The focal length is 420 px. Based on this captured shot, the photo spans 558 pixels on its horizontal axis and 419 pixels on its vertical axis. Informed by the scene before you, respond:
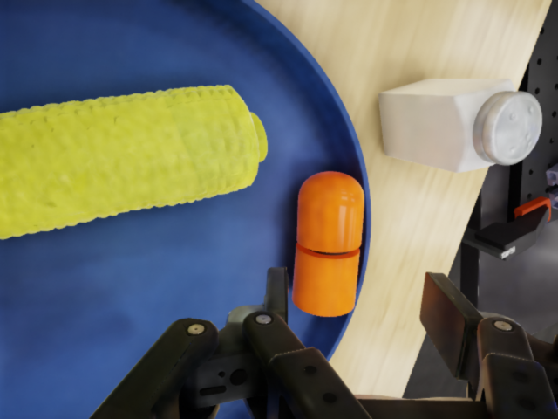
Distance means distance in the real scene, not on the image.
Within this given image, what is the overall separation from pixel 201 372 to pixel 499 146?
142 millimetres

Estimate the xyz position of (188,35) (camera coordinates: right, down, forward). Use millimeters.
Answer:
(-37, -72, 172)

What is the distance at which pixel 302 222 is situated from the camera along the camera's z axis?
0.198 metres

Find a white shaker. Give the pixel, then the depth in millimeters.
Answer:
(508,128), 167 millimeters

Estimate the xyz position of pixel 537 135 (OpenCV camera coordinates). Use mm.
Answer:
(110, -31, 177)

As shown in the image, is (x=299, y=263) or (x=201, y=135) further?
(x=299, y=263)

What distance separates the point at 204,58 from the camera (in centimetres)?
17.6

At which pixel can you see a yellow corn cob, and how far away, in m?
(57, 149), 0.129 m

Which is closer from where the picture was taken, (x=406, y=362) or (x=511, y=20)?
(x=511, y=20)

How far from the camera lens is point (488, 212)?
1.367ft

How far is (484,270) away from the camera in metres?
0.438

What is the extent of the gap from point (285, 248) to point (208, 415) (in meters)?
0.114

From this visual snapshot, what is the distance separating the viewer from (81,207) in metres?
0.137

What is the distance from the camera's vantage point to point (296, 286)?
20.9 centimetres

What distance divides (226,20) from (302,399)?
151 mm

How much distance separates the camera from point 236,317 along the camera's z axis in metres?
0.129

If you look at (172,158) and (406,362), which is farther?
(406,362)

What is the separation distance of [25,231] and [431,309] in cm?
14.4

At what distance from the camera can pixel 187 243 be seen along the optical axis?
0.196m
